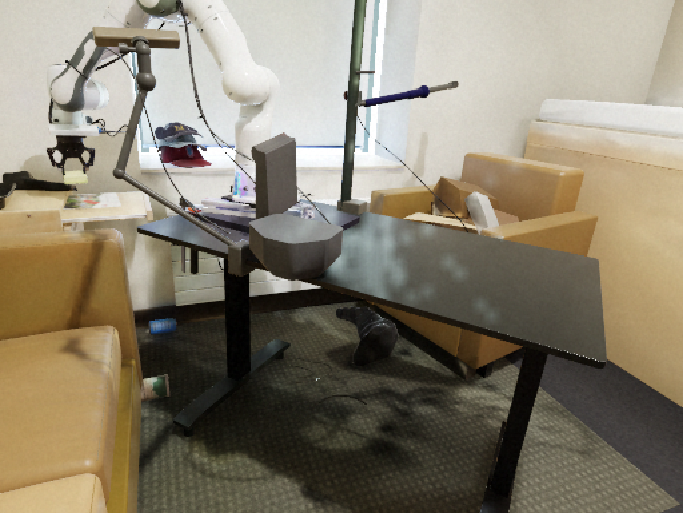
The z-distance from the camera to the dark crumpled cloth located at (376, 330) is 2.0m.
The z-distance from the camera to the open wooden drawer located at (131, 210) is 1.6m.
The z-distance from the camera to the grey upright block located at (283, 187) is 1.2m.
The z-distance from the camera to the spot at pixel (59, 262) is 1.2m.
